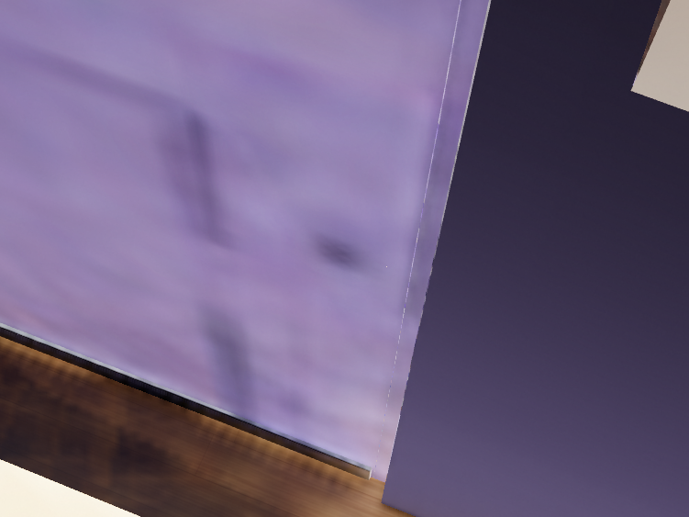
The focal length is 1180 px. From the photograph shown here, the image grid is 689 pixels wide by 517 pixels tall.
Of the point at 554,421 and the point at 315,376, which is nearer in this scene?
the point at 554,421

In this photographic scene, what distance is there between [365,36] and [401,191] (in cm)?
32.4

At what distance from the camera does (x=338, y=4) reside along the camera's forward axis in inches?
50.77

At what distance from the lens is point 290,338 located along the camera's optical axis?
89.29 inches

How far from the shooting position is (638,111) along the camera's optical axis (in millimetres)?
1167

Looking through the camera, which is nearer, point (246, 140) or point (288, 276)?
point (246, 140)

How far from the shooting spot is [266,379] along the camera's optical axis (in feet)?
8.37

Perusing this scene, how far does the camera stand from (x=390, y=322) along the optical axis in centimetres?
201.4

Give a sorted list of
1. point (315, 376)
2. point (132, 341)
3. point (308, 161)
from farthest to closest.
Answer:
point (132, 341)
point (315, 376)
point (308, 161)

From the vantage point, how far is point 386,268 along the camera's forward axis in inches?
72.08

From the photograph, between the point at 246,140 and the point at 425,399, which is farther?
the point at 425,399

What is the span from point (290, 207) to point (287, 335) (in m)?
0.54

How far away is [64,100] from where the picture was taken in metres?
1.75

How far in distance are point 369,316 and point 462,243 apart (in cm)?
50.2

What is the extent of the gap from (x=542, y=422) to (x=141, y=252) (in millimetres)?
783

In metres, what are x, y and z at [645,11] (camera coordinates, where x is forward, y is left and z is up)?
(1.040, -0.264, 0.217)

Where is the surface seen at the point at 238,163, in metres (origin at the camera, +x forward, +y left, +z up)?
(1.711, 0.153, 0.137)

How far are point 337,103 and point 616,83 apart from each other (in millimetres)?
424

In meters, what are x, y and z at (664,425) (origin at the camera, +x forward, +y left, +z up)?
(1.819, -0.492, -0.257)

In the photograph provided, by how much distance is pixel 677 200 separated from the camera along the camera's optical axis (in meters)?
1.28

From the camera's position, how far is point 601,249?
142.7 cm

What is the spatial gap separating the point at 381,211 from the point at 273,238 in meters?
0.28

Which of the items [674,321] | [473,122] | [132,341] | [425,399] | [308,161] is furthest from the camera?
[132,341]
